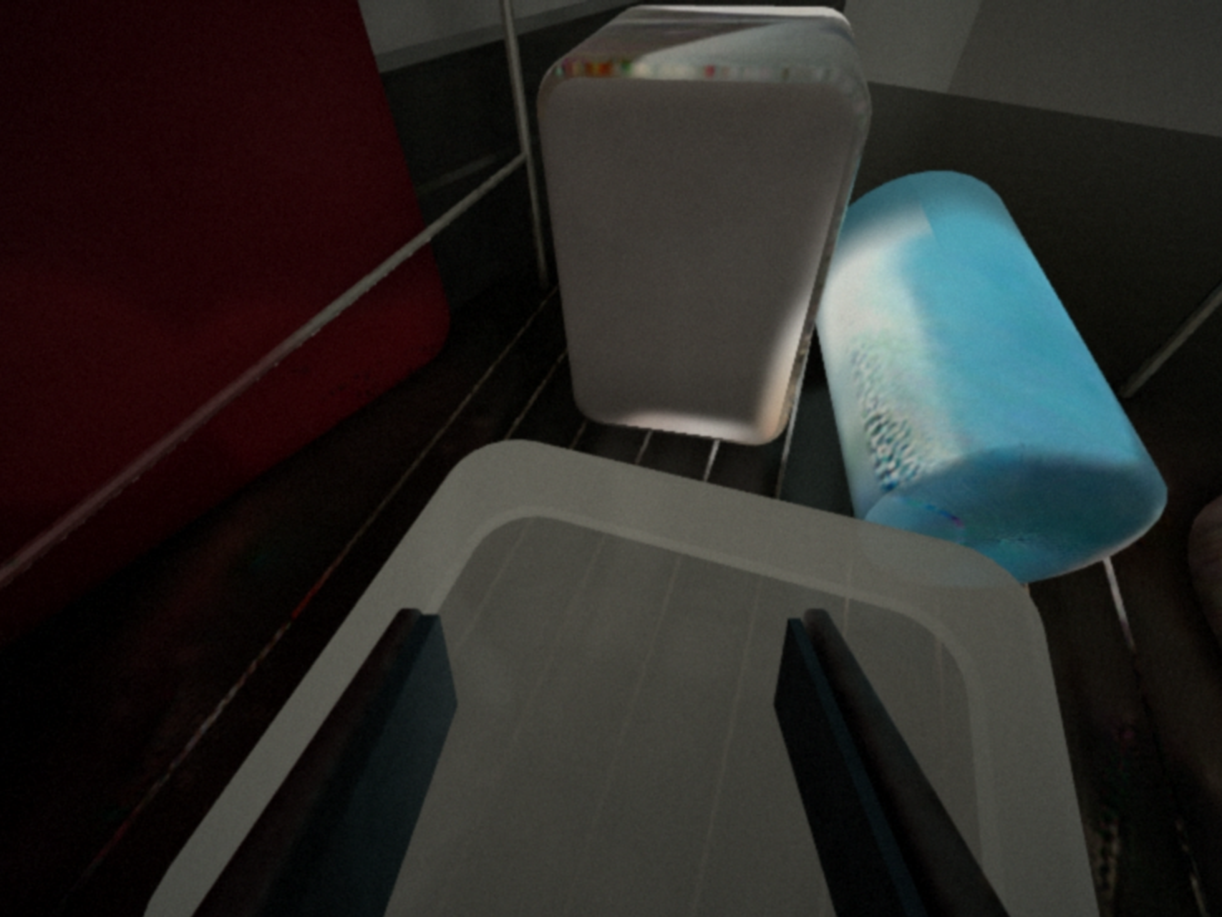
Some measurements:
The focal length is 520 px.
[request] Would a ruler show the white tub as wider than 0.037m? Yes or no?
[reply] Yes.
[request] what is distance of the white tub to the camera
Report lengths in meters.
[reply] 0.151
